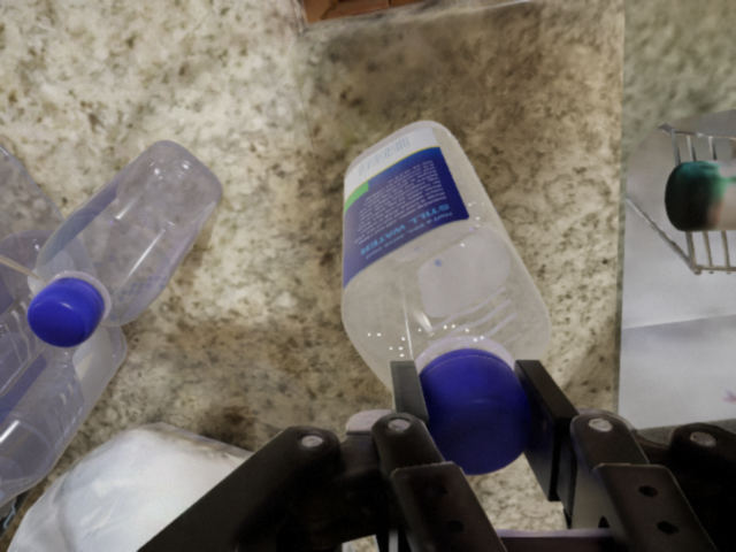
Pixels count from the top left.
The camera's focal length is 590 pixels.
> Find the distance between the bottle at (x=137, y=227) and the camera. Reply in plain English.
The depth of the bottle at (x=137, y=227) is 31.2 cm.
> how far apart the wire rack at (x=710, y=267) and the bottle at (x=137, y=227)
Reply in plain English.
The wire rack at (x=710, y=267) and the bottle at (x=137, y=227) are 44.6 cm apart.
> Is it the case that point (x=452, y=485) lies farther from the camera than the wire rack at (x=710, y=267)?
No.
